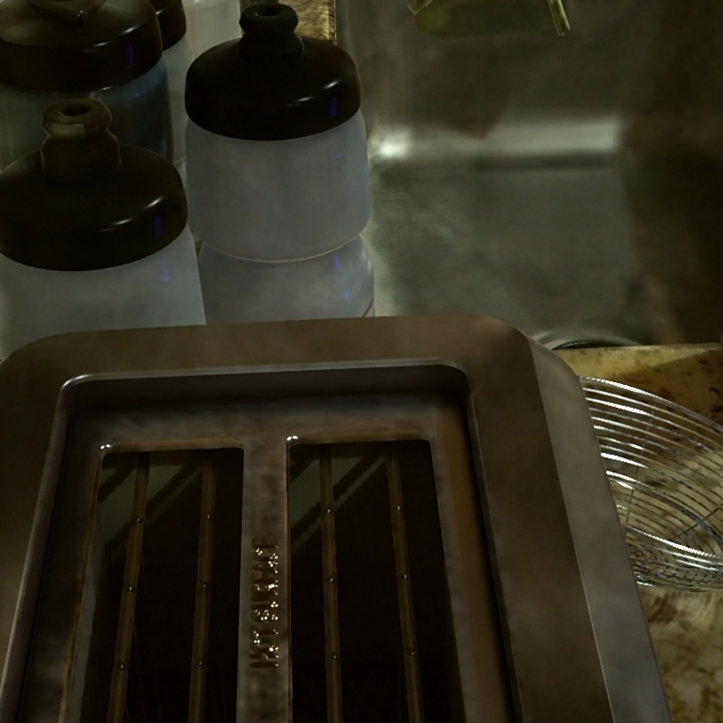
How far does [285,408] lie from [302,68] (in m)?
0.18

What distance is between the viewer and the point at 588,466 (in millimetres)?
481

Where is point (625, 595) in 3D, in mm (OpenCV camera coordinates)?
(66, 59, 436)

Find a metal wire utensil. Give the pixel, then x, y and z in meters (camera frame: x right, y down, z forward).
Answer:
[699, 587], at (0.123, 0.082, 0.632)

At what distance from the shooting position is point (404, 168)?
160.6 cm

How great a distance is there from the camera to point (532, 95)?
1.61 m

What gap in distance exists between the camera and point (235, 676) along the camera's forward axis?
56.3 centimetres

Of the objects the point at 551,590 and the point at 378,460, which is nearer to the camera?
the point at 551,590

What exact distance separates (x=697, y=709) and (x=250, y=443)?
0.26 meters

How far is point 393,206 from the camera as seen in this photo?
1545 mm

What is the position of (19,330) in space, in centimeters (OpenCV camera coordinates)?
(-11.5, -1.0, 58.3)

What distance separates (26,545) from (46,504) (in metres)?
0.03

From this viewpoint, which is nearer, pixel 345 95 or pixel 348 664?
pixel 348 664

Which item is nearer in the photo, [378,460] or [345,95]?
[378,460]

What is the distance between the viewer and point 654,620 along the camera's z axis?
713mm

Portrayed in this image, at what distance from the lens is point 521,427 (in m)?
0.49

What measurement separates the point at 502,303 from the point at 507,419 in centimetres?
93.2

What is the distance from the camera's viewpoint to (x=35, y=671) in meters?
0.42
